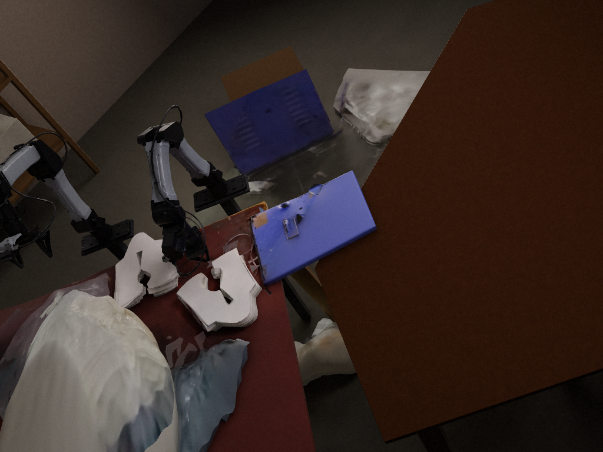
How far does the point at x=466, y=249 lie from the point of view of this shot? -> 1.74m
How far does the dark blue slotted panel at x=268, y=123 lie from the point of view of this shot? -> 3.47m
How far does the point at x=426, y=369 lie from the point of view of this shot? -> 1.57m
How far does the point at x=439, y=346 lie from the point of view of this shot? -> 1.60m
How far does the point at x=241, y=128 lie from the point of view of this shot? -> 3.44m
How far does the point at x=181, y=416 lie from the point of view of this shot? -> 1.69m
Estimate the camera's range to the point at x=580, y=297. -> 1.55m
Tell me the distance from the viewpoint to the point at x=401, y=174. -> 1.98m
